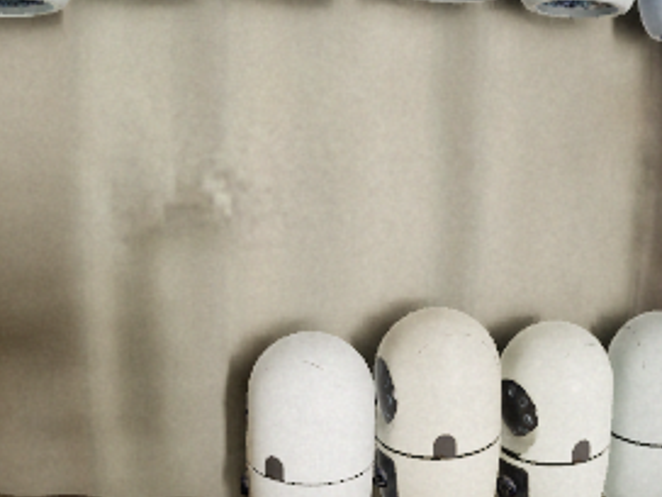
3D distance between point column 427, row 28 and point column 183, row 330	9 inches
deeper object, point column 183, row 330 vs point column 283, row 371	point column 183, row 330
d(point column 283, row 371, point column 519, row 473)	6 inches
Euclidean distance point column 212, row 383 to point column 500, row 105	9 inches
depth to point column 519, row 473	14 inches
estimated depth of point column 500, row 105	15 inches
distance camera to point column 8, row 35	13 inches
